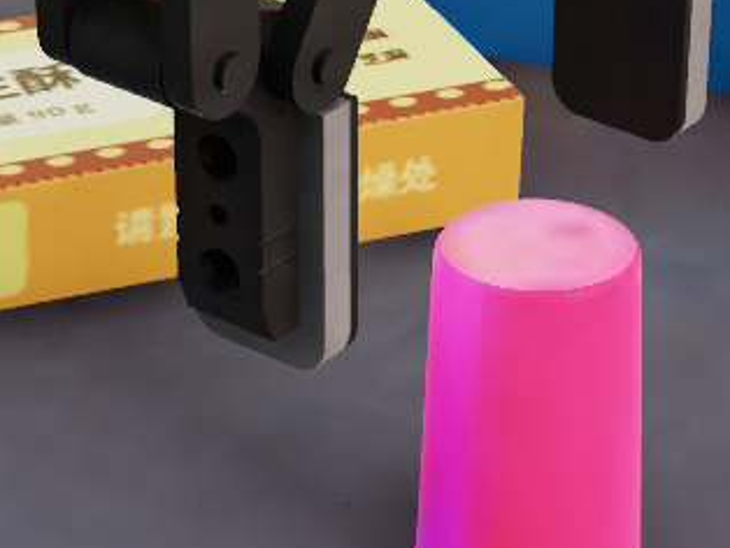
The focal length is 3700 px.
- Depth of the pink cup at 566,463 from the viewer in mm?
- around 503 mm
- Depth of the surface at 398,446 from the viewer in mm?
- around 561 mm
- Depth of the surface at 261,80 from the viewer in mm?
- around 440 mm
